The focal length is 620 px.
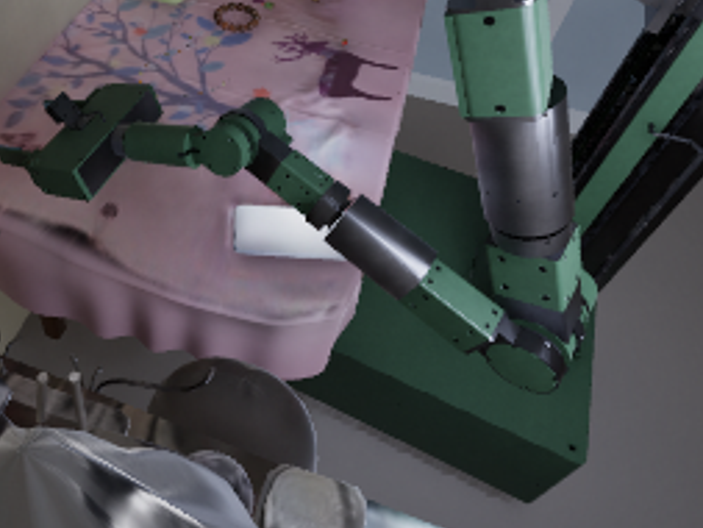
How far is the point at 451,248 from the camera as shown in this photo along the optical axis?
4.110 ft

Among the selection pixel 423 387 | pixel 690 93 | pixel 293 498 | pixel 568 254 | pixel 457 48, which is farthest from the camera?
pixel 423 387

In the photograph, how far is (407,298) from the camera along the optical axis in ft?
2.041

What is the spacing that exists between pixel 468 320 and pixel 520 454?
0.574m

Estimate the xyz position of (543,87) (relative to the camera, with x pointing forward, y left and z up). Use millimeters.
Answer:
(442, -122, 121)

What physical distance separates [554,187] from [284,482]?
0.308 m

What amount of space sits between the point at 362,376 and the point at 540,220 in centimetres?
63.0

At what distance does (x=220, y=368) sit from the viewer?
0.650 metres

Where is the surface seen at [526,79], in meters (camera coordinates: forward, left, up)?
(0.434, -0.111, 0.125)

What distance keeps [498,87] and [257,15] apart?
31.79 inches

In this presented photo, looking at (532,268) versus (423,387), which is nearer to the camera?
(532,268)

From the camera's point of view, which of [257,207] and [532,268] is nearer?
[532,268]

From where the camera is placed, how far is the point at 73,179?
1.880 ft

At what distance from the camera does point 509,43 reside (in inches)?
16.42

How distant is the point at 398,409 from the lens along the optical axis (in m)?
1.140

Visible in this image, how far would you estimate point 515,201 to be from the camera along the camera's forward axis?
1.684 feet

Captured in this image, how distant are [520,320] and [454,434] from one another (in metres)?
0.553

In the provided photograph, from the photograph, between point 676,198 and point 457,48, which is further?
point 676,198

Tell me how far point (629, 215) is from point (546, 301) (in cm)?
44.3

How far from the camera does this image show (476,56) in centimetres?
43.0

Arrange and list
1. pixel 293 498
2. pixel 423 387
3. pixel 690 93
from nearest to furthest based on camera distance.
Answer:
pixel 293 498
pixel 690 93
pixel 423 387

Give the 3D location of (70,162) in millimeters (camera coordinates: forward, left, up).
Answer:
(575, 286, 99)

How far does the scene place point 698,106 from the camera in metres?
0.818
